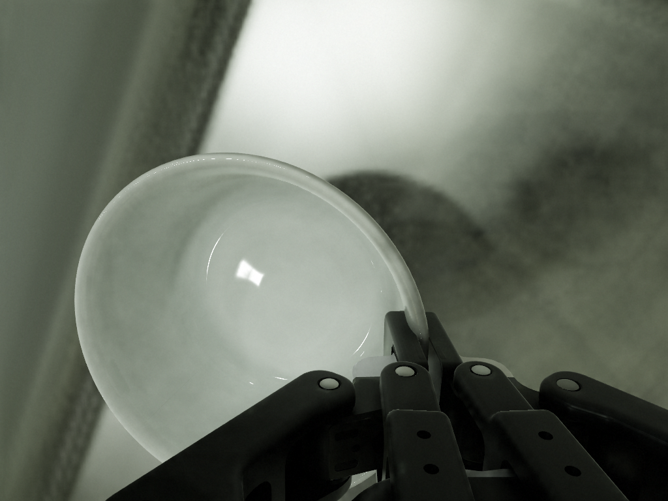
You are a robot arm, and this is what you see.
The surface at (486, 322) lies at roughly twenty-four centimetres from the camera.
The surface at (375, 57) lies at roughly twenty-two centimetres from the camera.
The surface at (658, 407) lies at roughly eleven centimetres from the camera.
The surface at (47, 276) lies at roughly twenty-four centimetres from the camera.
The surface at (70, 96) lies at roughly twenty centimetres from the camera.
The surface at (385, 294) lies at roughly nineteen centimetres from the camera.
Looking through the camera, the surface at (59, 432) is about thirty centimetres away.
